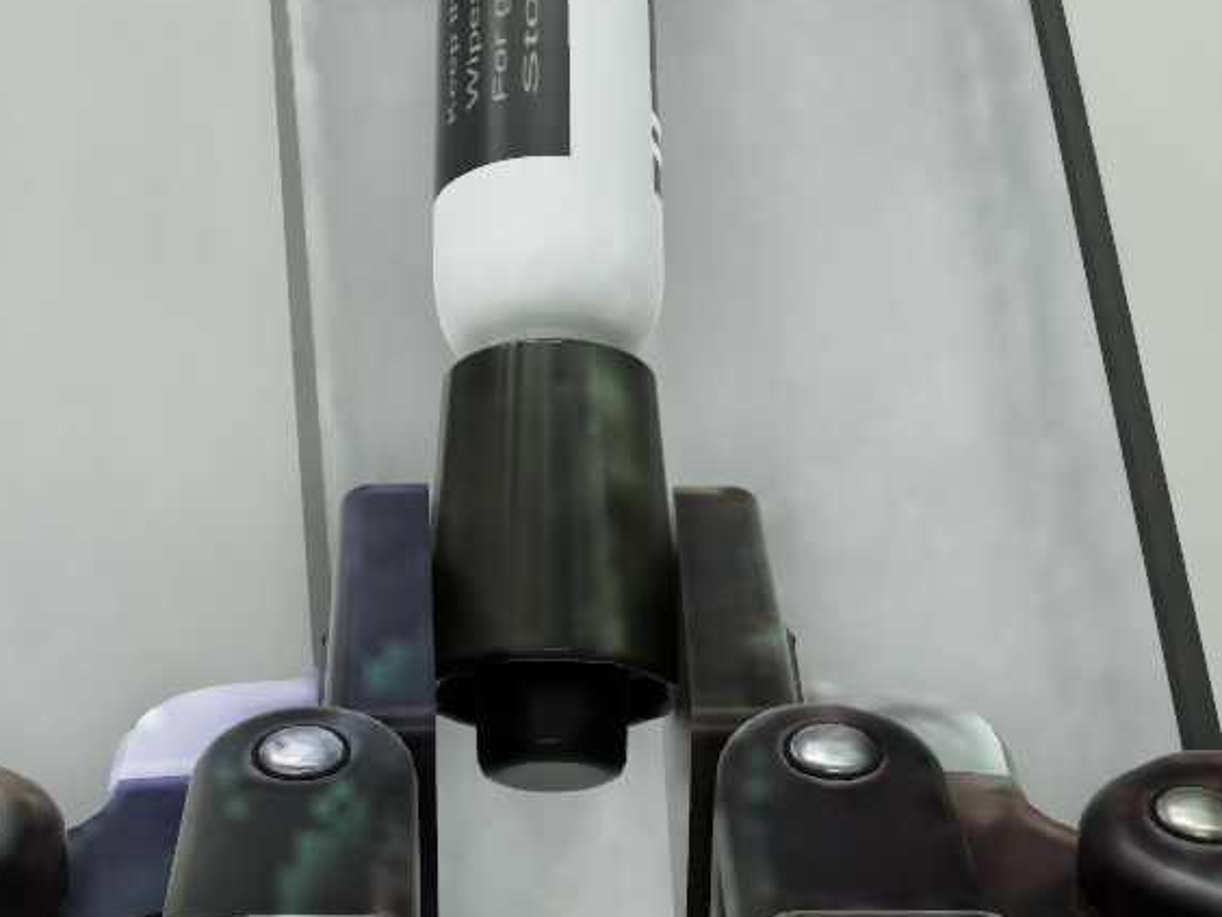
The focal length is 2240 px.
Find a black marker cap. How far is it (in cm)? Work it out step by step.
Position in the image: (525, 488)
Edge pixels: (546, 338), (561, 793)
Span in the image = √((561 − 546)² + (793 − 338)²) = 455 px
True span ≈ 3.0 cm
Distance = focal length × true span ÷ span in the image = 2240 × 3.0 ÷ 455 = 14.8 cm
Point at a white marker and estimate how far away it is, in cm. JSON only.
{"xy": [525, 163], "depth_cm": 16.0}
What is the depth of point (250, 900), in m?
0.11
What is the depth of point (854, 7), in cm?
20.1
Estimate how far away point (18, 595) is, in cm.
15.7
